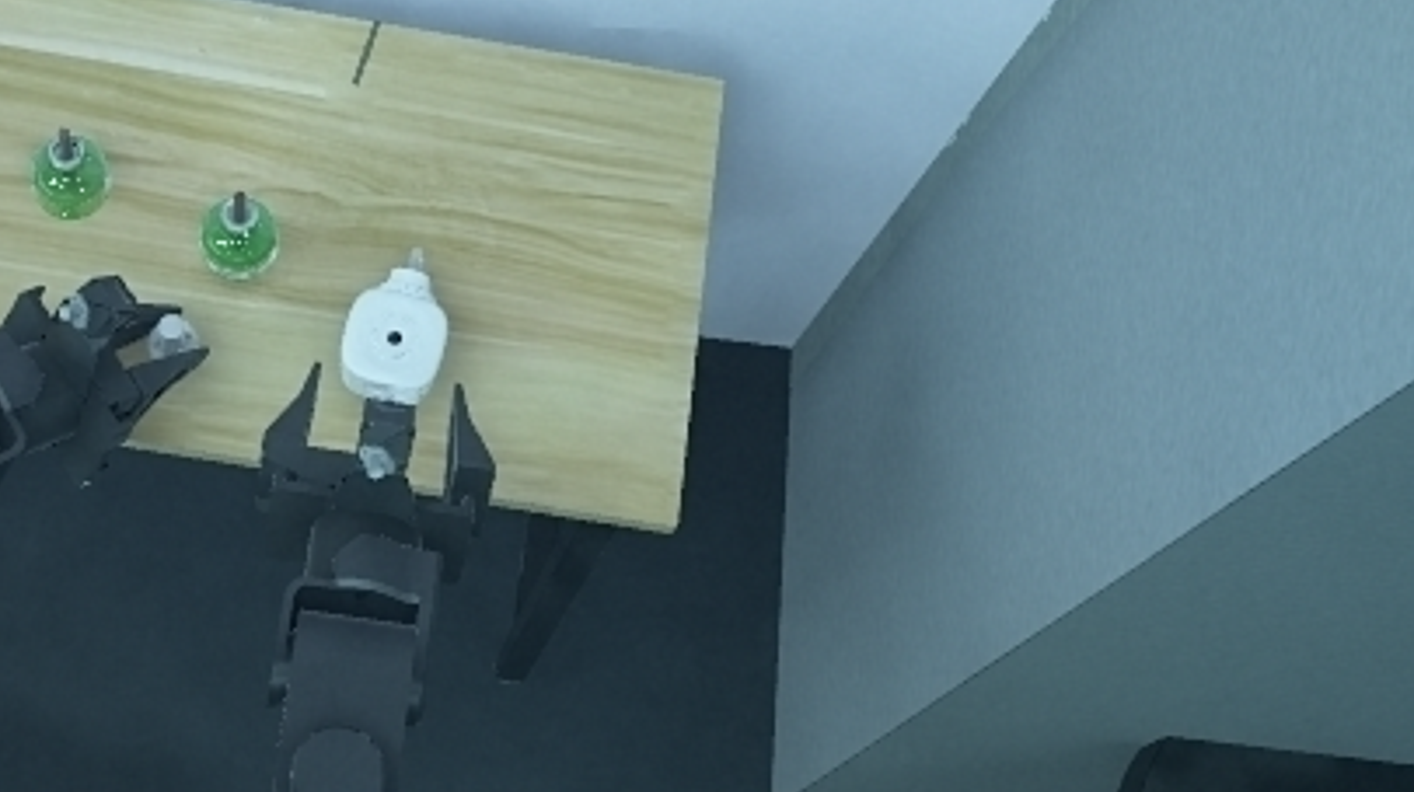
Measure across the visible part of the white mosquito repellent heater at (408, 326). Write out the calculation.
Real size: about 6.0 cm
Opposite edges: (345, 326), (446, 326)
Size in pixels = 446 - 345 = 101 px
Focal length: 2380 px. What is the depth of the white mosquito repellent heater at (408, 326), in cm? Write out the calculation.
Depth = focal length * real size / size in pixels = 2380 * 6.0 / 101 = 141.4 cm
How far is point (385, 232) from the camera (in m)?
1.479
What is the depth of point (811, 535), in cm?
201.4
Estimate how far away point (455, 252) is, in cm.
147.8
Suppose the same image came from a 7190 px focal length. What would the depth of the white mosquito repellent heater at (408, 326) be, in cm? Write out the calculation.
Depth = focal length * real size / size in pixels = 7190 * 6.0 / 101 = 427.1 cm
